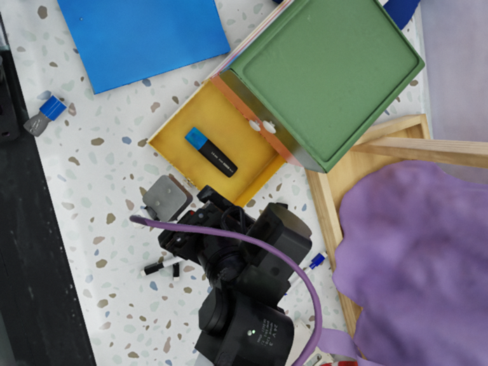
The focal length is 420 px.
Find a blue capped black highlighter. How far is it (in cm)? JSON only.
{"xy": [220, 159], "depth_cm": 71.4}
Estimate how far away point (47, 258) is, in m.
0.68
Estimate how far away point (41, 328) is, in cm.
69.3
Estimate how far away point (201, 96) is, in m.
0.71
